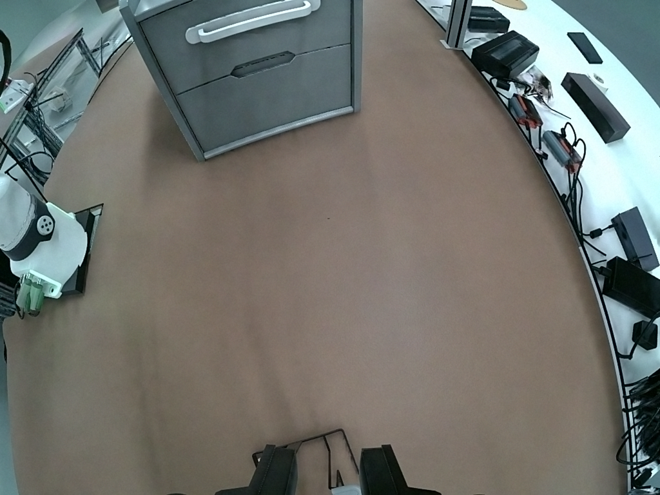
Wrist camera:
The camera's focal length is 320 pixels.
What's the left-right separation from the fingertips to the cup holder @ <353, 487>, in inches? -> Right: 0.8 in.
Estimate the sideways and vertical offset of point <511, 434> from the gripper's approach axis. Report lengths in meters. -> Right: 0.265 m, down: 0.131 m.
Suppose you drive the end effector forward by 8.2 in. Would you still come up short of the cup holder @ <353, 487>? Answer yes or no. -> No.
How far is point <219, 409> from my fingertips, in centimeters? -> 32.4 cm.
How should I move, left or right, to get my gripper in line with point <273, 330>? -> Left.
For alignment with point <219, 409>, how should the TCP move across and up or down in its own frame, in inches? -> Left: 6.2 in, down: 3.3 in.
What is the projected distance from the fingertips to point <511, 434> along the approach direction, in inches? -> 9.3 in.
